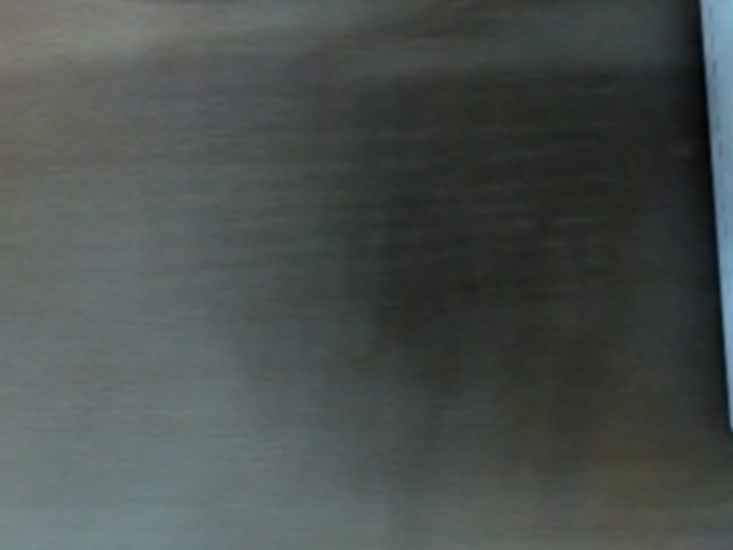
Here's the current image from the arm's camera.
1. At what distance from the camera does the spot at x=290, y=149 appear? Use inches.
around 7.9 inches
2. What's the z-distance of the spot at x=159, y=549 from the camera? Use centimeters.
around 19.5 centimeters
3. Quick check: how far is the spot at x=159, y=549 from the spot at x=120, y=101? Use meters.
around 0.073 meters
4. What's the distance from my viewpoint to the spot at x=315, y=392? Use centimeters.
around 19.6 centimeters
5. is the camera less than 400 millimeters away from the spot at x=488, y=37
yep
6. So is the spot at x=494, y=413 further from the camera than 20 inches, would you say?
nope
